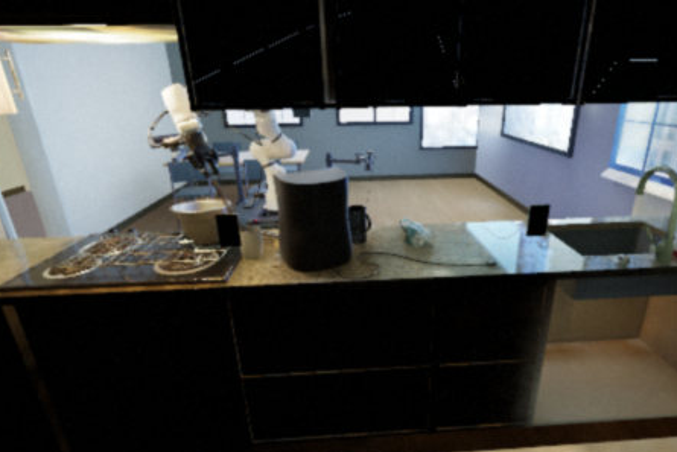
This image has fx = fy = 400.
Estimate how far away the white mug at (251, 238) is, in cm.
172.6
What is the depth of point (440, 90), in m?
1.228
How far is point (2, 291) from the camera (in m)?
1.383
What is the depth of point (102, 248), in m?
1.696
